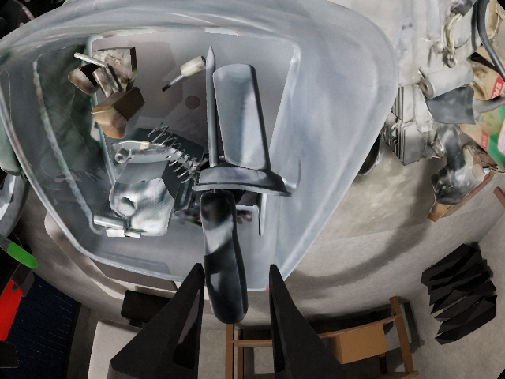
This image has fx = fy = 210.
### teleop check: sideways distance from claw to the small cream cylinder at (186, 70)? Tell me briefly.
Something like 2.5 centimeters left.

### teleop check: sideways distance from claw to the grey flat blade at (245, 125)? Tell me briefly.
Something like 0.7 centimeters right.

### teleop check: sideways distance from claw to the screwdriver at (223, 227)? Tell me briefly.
Something like 0.5 centimeters left.

